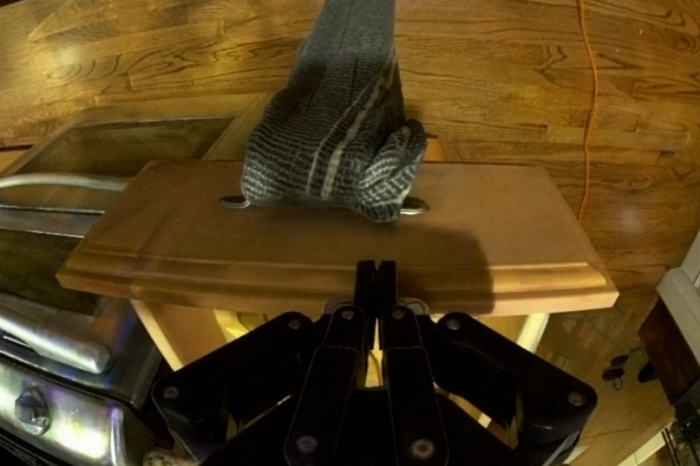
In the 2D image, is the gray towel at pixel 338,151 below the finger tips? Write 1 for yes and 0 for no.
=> 0
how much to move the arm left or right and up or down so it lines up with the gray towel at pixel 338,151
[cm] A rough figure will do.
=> left 2 / up 5
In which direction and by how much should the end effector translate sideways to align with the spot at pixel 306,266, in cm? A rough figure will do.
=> left 4
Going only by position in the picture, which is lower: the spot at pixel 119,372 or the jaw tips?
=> the spot at pixel 119,372
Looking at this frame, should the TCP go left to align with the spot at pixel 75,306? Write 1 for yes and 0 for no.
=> 1
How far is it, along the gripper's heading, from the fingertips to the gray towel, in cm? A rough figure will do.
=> 4
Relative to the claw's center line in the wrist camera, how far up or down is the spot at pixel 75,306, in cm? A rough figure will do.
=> down 16
